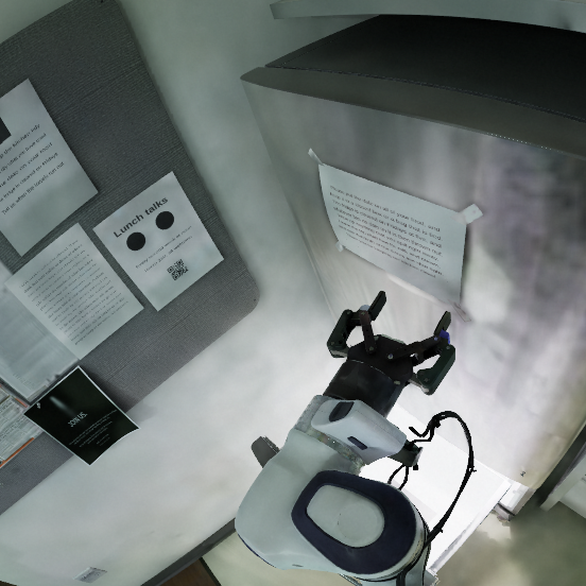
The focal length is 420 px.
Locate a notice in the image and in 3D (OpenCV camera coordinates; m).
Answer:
[154,235], at (-0.316, -0.126, 0.902)

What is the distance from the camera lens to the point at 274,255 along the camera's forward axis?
1.149 meters

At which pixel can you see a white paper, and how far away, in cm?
(407, 228), 56.0 cm

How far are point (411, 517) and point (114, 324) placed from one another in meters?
0.829

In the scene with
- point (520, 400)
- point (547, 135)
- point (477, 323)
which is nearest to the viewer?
point (547, 135)

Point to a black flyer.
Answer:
(99, 417)

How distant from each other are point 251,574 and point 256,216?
1608 mm

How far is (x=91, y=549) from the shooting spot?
4.227ft

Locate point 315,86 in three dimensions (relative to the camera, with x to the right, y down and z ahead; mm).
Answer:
(29, -300, 554)

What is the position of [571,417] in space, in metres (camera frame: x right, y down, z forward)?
(0.455, 0.220, 0.562)

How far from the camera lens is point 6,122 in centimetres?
59.9

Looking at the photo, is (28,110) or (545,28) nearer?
(545,28)

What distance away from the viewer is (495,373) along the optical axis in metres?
0.641

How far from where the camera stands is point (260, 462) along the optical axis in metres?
1.236

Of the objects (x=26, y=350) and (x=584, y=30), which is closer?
(x=584, y=30)

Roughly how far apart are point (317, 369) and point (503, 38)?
4.111 feet

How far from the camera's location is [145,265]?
92.6 cm

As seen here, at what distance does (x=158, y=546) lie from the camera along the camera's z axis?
1517 mm

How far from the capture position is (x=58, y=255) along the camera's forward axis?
78.7cm

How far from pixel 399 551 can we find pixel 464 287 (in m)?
0.376
